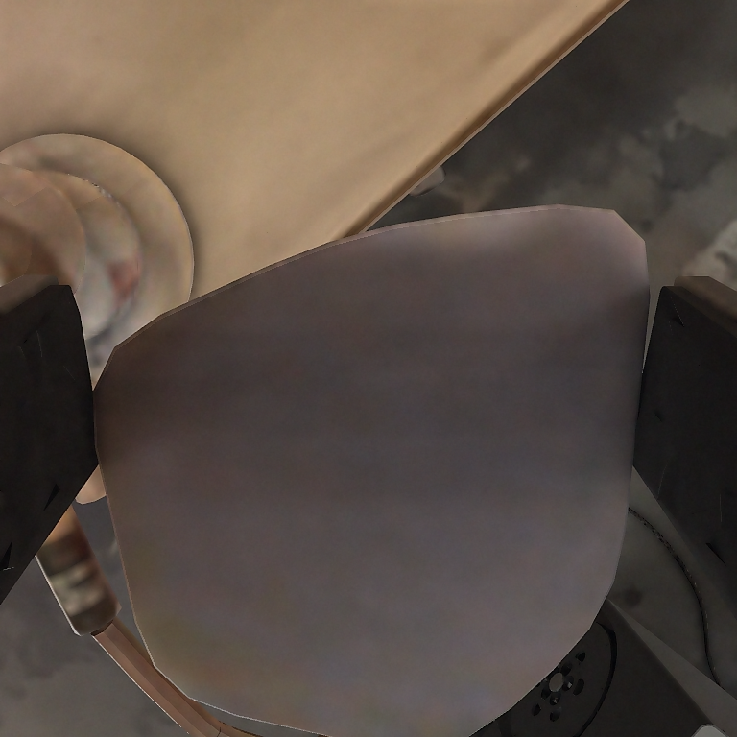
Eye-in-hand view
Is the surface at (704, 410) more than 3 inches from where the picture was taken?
No

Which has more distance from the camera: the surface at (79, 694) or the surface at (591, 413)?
It's the surface at (79, 694).

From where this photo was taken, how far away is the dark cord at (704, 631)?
About 36.5 inches from the camera.

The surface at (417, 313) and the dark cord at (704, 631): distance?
It comes to 41.0 inches.

